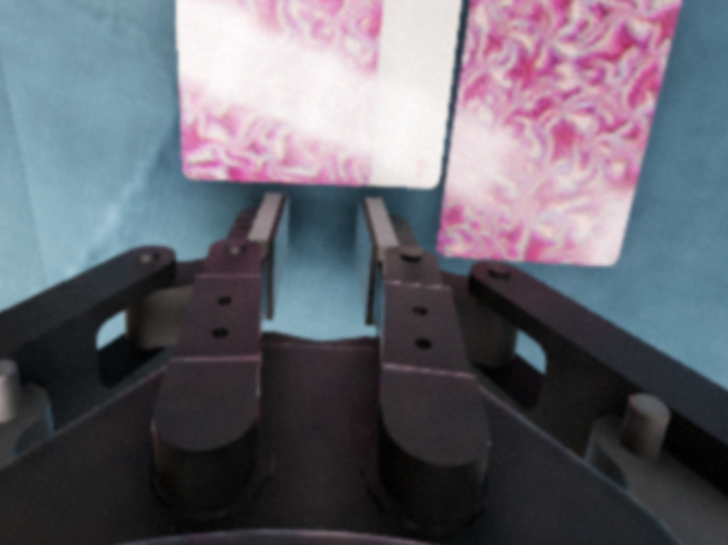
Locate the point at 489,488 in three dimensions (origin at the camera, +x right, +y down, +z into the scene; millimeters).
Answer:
(13, 23, 69)

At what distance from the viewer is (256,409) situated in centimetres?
6.3

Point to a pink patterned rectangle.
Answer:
(566, 31)

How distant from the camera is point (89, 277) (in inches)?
3.84

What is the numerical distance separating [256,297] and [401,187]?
0.268ft

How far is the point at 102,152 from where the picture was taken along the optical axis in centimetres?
14.4

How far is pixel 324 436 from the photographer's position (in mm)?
72

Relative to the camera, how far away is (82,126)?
0.14 m

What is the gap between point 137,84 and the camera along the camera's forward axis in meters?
0.14

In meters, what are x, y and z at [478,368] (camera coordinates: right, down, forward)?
(0.022, 0.017, 0.119)

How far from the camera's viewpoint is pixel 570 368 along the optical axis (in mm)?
97

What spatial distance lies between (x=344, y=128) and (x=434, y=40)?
0.115ft

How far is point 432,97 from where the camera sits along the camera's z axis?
0.14 metres

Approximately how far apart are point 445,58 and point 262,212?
67 millimetres

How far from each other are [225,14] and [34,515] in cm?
11.7
